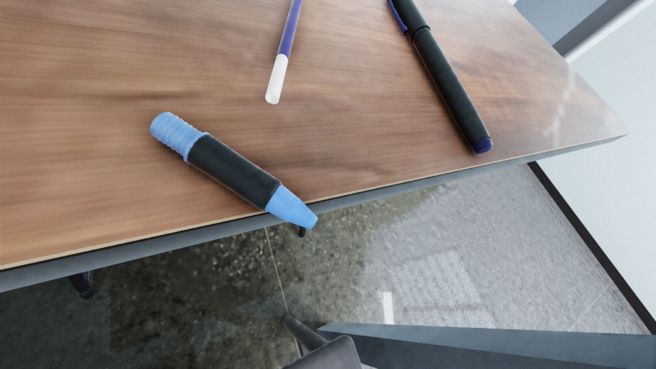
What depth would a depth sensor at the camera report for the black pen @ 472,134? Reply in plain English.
13.3 centimeters, roughly.
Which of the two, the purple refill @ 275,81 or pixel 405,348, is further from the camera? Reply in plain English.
Pixel 405,348, it's more distant.
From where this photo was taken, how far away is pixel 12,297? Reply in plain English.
The camera is 54.1 centimeters from pixel 12,297.
